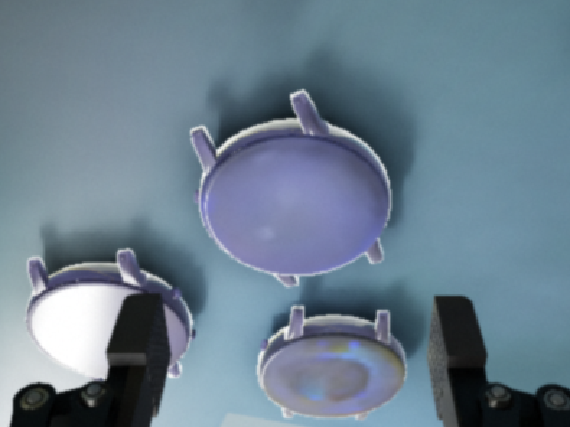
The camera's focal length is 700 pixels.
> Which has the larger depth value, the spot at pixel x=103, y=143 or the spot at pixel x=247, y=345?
The spot at pixel x=247, y=345
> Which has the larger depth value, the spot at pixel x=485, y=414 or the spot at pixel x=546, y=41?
The spot at pixel x=546, y=41
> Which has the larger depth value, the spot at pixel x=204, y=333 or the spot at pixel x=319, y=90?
The spot at pixel x=204, y=333
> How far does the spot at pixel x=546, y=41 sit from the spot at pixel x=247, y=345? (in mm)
134 millimetres
